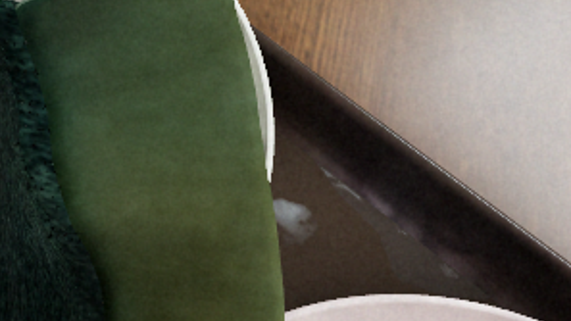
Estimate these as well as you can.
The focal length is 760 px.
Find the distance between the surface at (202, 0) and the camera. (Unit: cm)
Approximately 7.9 cm.

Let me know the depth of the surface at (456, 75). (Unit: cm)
Approximately 28.3 cm.

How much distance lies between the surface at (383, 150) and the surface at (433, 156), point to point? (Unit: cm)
Approximately 2.6 cm.

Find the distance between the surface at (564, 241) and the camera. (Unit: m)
Approximately 0.261 m.

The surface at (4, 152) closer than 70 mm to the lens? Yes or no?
No.

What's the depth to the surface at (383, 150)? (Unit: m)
Approximately 0.249 m.

